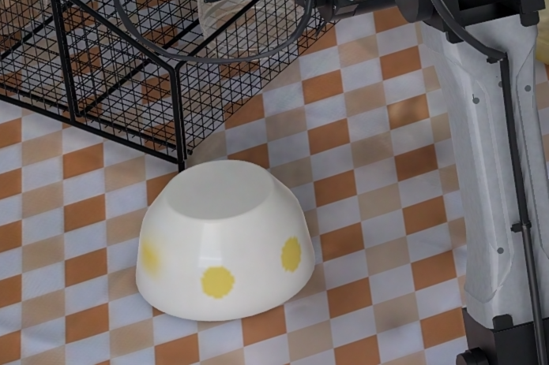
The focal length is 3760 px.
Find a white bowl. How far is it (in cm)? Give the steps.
Location: (259, 240)
Edges: (139, 240), (311, 240)
Apparent size = 311 - 139 = 172 px
Real size ≈ 12.1 cm
Depth = focal length · real size / apparent size = 3760 · 12.1 / 172 = 264.5 cm
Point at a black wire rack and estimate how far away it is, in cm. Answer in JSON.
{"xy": [178, 123], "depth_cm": 273.7}
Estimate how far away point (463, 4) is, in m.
2.287
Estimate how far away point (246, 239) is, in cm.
260.1
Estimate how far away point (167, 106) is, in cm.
273.6
